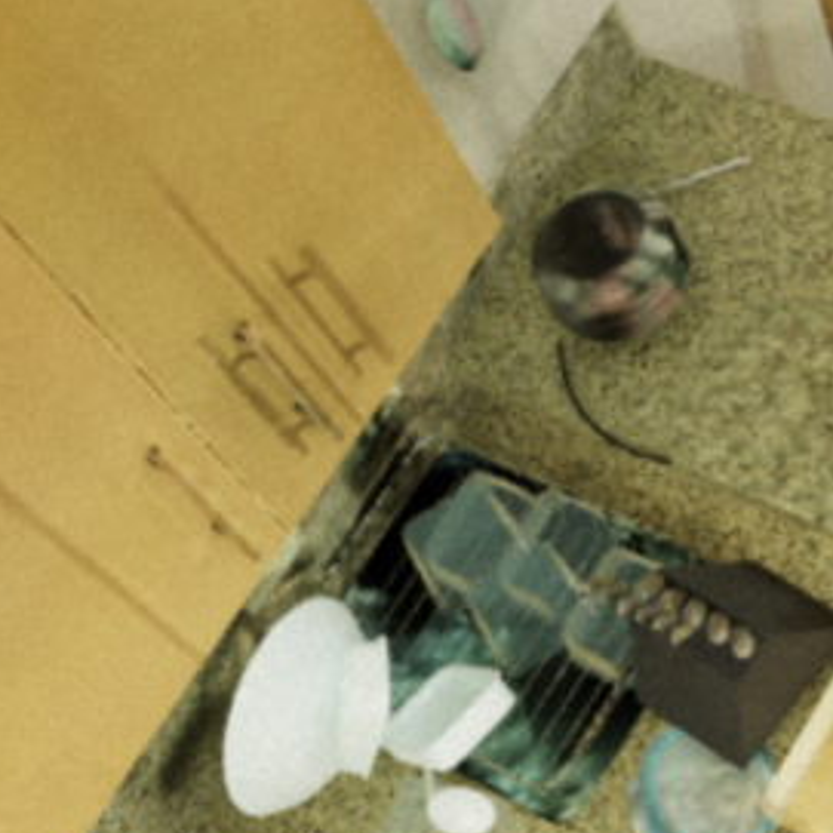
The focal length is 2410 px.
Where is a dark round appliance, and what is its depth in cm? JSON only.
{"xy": [622, 268], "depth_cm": 281.4}
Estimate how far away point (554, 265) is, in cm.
283.9
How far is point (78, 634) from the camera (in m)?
2.117
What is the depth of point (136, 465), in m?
2.100
